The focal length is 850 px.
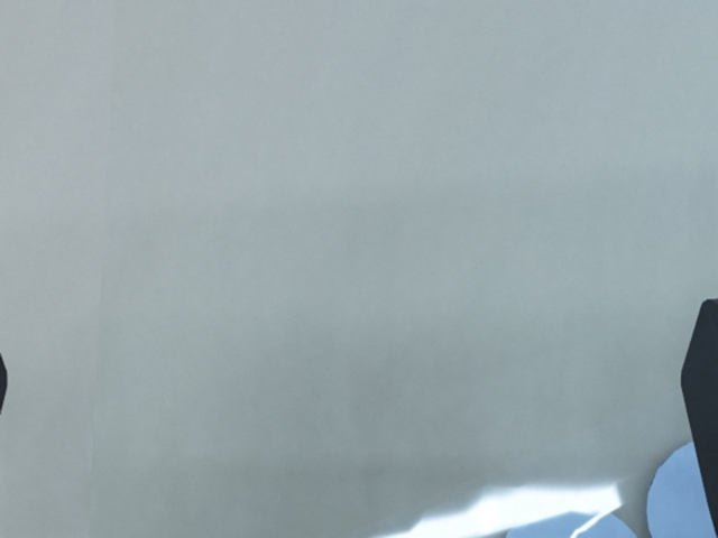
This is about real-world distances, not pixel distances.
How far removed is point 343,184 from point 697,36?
77 millimetres

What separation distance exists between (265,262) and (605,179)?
71mm

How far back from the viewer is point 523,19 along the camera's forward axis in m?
0.178

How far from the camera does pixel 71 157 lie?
7.75 inches

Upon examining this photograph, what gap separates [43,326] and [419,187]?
89 millimetres

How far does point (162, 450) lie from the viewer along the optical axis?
0.177m

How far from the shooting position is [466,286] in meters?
0.169

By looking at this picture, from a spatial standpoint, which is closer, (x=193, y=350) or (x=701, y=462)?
(x=701, y=462)

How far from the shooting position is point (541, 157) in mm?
171

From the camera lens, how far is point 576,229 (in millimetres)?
167

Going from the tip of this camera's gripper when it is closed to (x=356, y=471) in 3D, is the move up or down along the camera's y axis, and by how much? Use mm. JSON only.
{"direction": "down", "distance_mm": 31}

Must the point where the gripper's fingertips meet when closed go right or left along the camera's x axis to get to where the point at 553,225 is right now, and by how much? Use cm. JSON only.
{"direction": "right", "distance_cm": 4.0}

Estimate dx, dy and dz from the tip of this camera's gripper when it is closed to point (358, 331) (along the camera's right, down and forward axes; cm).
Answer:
(0.2, 0.4, 6.3)

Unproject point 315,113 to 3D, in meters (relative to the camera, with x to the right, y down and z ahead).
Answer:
(-0.009, -0.034, 0.184)

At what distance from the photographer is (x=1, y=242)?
0.196 meters

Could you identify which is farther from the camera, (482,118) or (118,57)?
(118,57)

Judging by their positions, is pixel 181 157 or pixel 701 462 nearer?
pixel 701 462

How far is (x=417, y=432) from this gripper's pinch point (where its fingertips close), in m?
0.062

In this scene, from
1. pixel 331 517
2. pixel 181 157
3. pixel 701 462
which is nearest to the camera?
pixel 701 462

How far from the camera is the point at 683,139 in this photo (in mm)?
166

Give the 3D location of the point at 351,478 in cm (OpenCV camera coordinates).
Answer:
(-0.1, 4.1, 16.7)

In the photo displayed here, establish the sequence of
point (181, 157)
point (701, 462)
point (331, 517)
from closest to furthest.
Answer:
1. point (701, 462)
2. point (331, 517)
3. point (181, 157)

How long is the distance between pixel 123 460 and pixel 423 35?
110mm

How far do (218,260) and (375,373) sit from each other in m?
0.043

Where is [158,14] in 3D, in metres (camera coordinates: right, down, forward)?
(-0.047, -0.060, 0.199)

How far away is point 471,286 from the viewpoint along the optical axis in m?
0.169

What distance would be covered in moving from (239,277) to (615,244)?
0.077 meters
